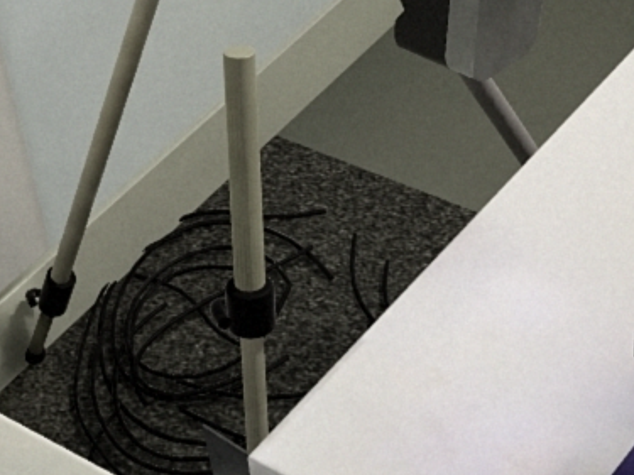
Q: Checking: how far is the spot at pixel x=198, y=71 from my camera right now? Don't use digits.
A: Seven feet.
Q: Now determine: the spot at pixel x=144, y=21 or the spot at pixel x=196, y=232, which is farther from the camera?
A: The spot at pixel x=196, y=232.
Q: Roughly how far is the spot at pixel x=144, y=21 from the spot at pixel x=196, y=232 in the actual scene? Don't use digits.
A: Two feet.
